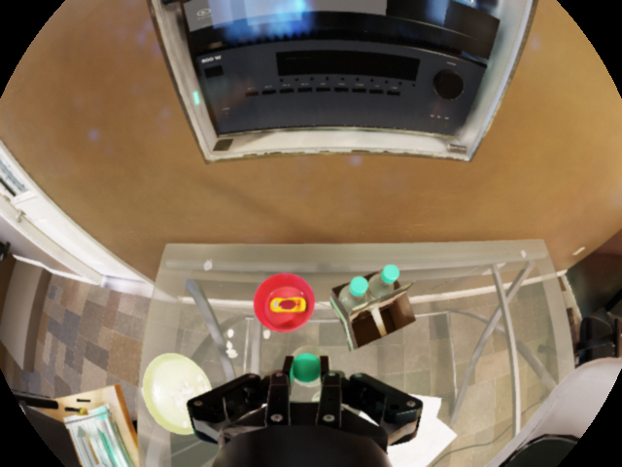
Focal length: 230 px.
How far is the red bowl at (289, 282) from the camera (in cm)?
45.6
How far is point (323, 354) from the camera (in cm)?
22.5
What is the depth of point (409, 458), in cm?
27.1
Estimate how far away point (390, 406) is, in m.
0.098
